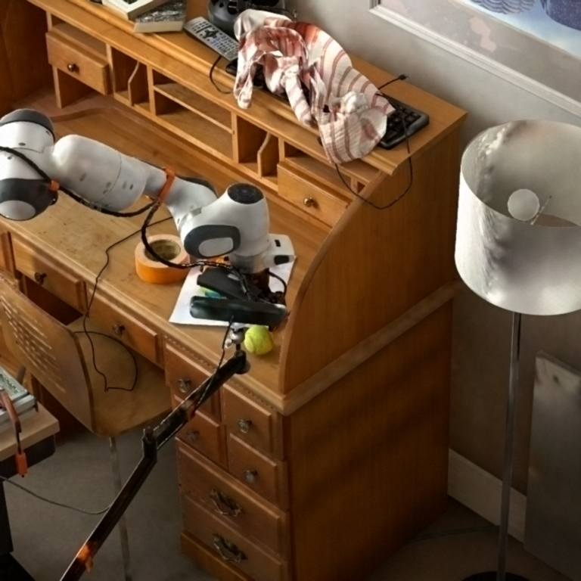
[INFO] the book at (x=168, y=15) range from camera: 4.3 m
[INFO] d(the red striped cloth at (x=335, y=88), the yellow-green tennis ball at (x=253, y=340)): 0.5 m
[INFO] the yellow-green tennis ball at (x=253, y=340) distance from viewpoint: 4.1 m
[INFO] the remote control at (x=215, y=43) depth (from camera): 4.2 m
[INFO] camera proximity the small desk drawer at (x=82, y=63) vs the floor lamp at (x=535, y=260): the floor lamp
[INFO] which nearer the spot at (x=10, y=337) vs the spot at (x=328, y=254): the spot at (x=328, y=254)
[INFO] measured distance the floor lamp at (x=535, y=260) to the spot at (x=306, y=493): 0.9 m
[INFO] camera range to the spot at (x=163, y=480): 4.9 m
